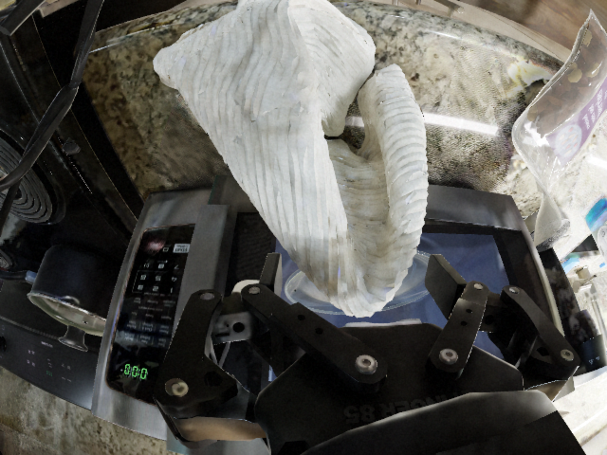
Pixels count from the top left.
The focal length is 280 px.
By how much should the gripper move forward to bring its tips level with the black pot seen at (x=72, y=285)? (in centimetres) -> Something like 10.0 centimetres.
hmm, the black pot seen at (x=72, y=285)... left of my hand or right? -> The black pot seen at (x=72, y=285)? left.
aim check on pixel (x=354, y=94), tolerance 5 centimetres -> Nope
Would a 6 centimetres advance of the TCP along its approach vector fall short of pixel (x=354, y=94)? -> Yep
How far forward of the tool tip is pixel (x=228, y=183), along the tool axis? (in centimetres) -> 12.7 centimetres more.
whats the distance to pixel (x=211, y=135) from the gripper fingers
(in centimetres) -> Distance is 11.4 centimetres.
